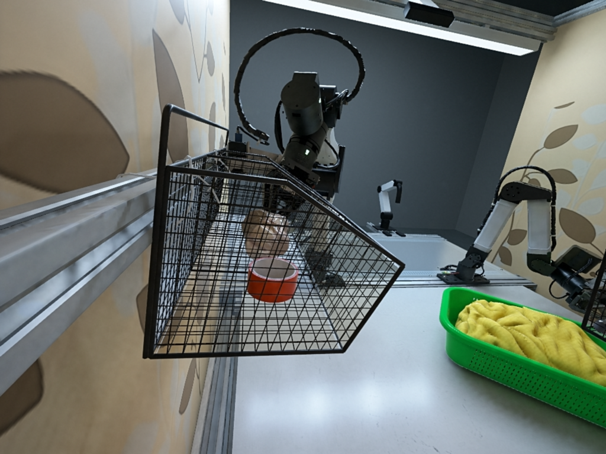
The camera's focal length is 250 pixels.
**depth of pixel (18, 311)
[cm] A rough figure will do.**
7 cm.

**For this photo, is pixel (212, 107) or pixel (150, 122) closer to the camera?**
Pixel (150, 122).

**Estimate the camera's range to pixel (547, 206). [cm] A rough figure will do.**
80 cm.

